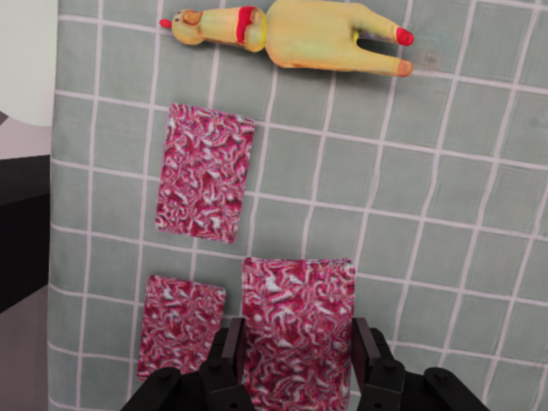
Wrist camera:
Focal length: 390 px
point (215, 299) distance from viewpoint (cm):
27.6
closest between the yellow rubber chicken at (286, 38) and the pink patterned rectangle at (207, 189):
yellow rubber chicken
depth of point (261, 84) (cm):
25.3
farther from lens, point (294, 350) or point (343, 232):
point (343, 232)
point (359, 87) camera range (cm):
25.0
